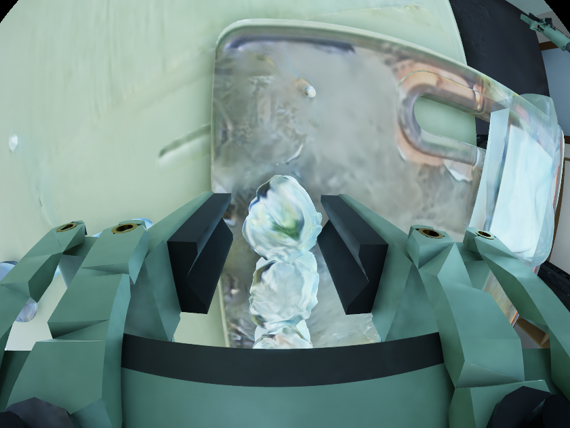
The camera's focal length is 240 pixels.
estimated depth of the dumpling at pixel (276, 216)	0.095 m.
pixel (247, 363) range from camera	0.021 m.
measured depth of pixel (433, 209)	0.122 m.
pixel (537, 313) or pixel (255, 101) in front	Pixel (537, 313).
